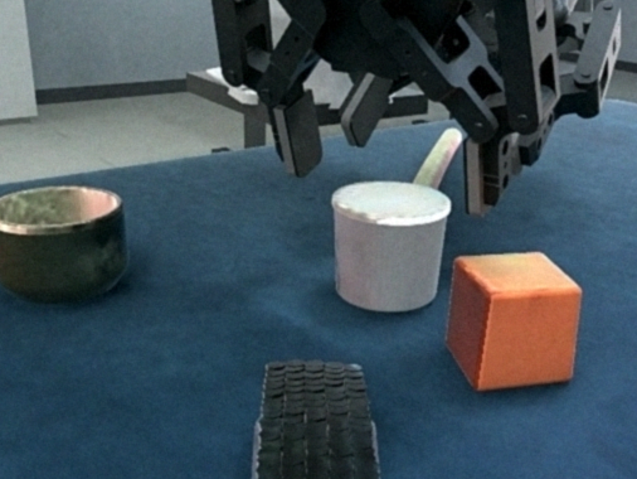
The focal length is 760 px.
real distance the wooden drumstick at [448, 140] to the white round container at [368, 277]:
28.2 cm
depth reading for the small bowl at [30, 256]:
33.6 cm
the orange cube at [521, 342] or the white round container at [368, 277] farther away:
The white round container
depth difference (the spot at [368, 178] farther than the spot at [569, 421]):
28.0 cm
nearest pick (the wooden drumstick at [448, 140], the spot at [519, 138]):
The spot at [519, 138]
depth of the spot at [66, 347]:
31.6 cm
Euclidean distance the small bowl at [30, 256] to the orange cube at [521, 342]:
20.8 cm
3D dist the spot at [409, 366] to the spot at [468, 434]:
4.8 cm
